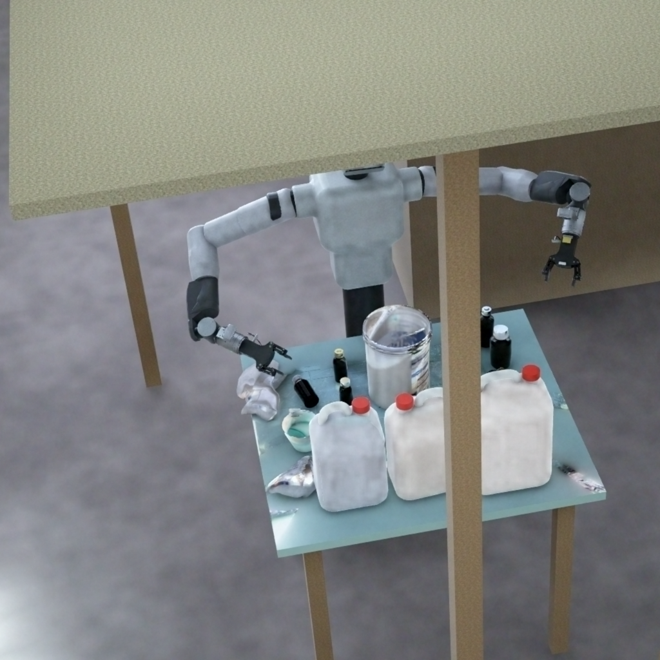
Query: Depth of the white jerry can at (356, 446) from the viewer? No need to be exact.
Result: I'd estimate 3.8 metres.
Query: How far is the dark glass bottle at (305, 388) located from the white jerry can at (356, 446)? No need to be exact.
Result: About 0.5 metres apart.
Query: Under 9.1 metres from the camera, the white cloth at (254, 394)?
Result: Yes
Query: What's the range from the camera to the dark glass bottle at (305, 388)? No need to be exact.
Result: The dark glass bottle at (305, 388) sits about 4.3 metres away.
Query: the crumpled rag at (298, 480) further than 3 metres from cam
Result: Yes
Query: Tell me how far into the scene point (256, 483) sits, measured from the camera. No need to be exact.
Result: About 5.1 metres.
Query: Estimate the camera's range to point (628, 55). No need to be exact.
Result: Point (628, 55) sits about 2.5 metres away.
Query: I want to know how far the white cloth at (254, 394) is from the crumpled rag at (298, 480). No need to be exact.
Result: About 0.4 metres, straight-line.
